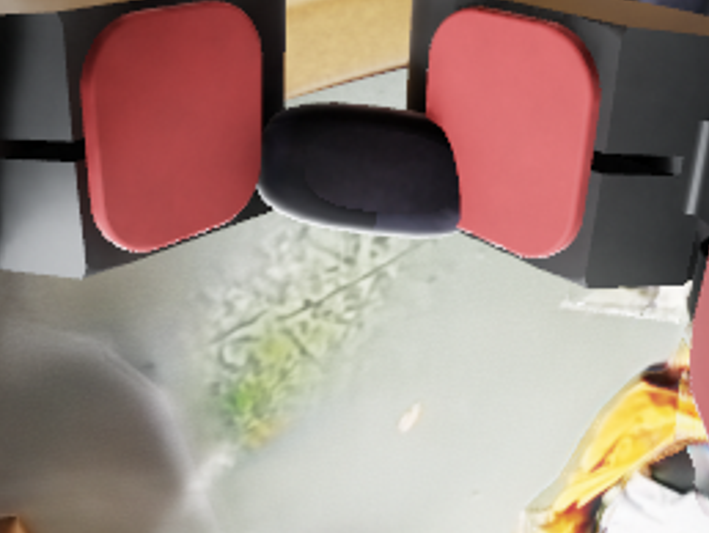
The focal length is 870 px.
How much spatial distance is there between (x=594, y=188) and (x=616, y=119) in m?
0.010

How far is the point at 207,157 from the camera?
0.412ft

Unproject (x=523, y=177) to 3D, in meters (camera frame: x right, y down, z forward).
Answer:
(0.024, -0.013, 0.121)

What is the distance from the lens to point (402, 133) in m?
0.130

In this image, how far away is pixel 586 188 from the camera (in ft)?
0.380

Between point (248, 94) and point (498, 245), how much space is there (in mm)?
43

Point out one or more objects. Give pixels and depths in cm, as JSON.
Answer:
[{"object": "black rounded block", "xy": [408, 185], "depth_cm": 13.1}]

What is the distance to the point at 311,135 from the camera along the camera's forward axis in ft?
0.424

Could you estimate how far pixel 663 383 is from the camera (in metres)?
1.029

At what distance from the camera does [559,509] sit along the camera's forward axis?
3.995ft

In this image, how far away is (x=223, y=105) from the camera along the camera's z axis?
12.5cm

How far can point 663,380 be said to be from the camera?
1031 millimetres

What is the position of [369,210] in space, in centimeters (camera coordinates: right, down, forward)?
(0.2, -0.9, 13.1)
